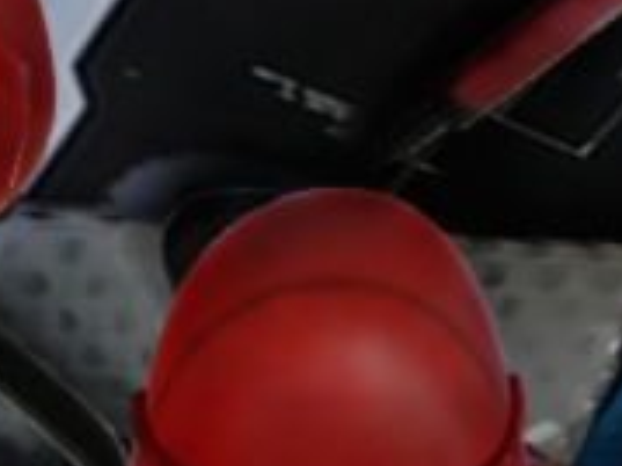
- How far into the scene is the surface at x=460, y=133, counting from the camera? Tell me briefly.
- Looks like 0.262 m.
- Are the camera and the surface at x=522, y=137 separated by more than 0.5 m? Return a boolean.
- False
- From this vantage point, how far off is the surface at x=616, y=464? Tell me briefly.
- 0.323 m.
